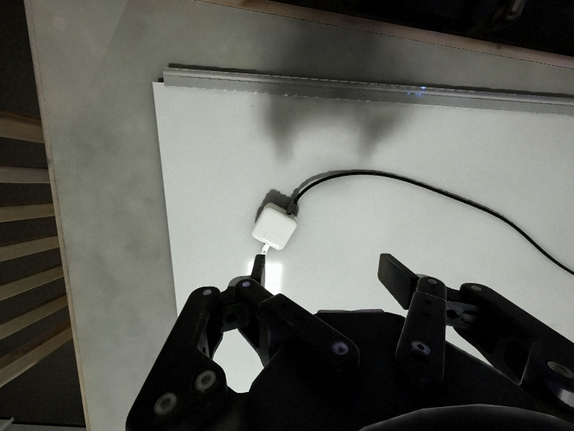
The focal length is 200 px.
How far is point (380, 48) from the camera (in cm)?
22.6
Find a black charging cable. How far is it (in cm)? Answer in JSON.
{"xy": [386, 174], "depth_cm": 24.8}
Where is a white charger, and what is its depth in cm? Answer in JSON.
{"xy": [274, 228], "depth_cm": 23.8}
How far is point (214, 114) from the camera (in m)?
0.23
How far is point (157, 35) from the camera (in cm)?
21.8
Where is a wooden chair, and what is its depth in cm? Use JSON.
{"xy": [53, 340], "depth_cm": 37.1}
